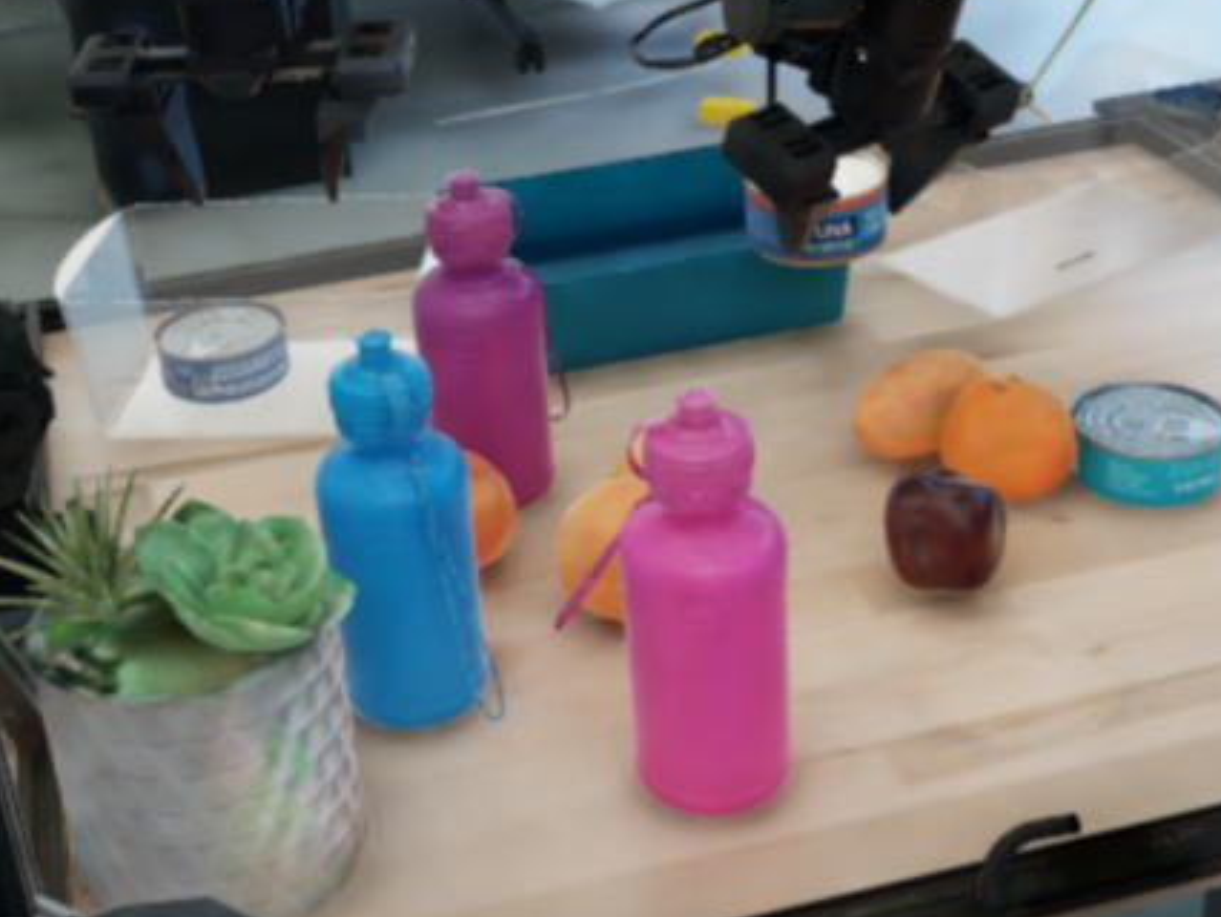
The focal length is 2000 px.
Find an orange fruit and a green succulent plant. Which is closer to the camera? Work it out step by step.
Orange fruit: at (1007, 439), depth ≈ 108.1 cm
Green succulent plant: at (204, 694), depth ≈ 79.2 cm
Comparison: 79.2 < 108.1
Answer: green succulent plant
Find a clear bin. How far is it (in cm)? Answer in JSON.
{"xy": [1036, 196], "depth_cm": 126.0}
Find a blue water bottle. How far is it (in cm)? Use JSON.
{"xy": [419, 494], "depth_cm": 90.7}
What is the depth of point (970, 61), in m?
1.176
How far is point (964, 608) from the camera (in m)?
1.019
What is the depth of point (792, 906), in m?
0.824
